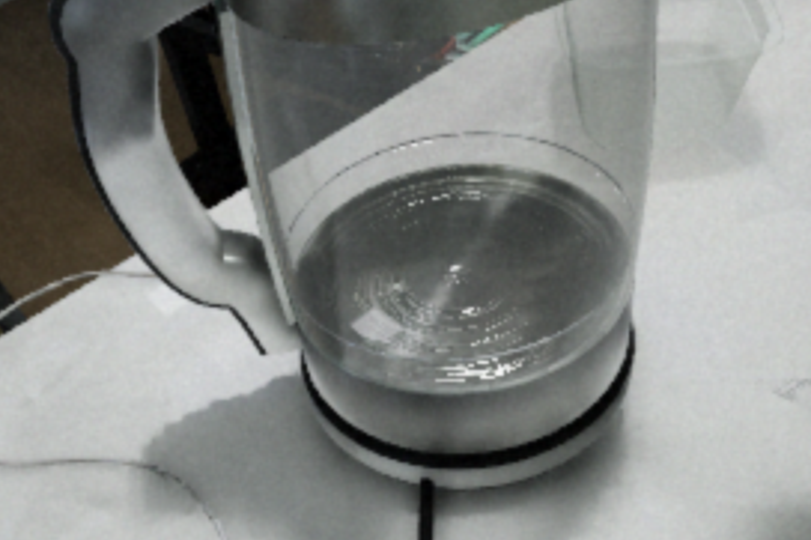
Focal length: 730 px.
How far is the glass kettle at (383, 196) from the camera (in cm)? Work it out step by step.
True size ≈ 19.1 cm
Edge pixels: (98, 196), (646, 196)
Apparent size = 646 − 98 = 548 px
Distance from the camera = focal length × true size / apparent size = 730 × 19.1 / 548 = 25.4 cm
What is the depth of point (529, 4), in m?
0.178
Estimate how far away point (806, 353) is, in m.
0.330
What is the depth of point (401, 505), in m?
0.317
